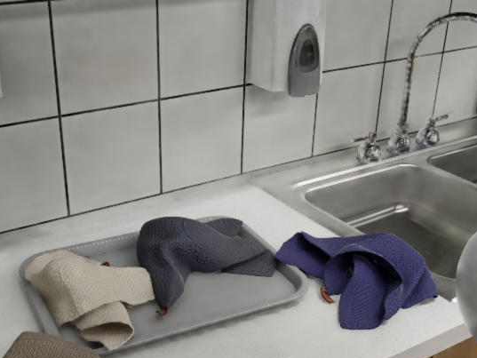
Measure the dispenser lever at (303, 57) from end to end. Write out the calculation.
Real span ≈ 14.0 cm
Edge pixels: (303, 24), (303, 96)
Span in pixels = 96 − 24 = 72 px
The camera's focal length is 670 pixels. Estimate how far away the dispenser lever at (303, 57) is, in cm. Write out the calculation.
Distance from the camera = focal length × real span ÷ span in pixels = 670 × 14.0 ÷ 72 = 130.3 cm
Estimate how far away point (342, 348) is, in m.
0.942
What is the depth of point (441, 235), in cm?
150.7
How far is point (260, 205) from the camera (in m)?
1.353
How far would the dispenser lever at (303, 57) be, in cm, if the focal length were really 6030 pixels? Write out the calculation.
Distance from the camera = focal length × real span ÷ span in pixels = 6030 × 14.0 ÷ 72 = 1172.5 cm
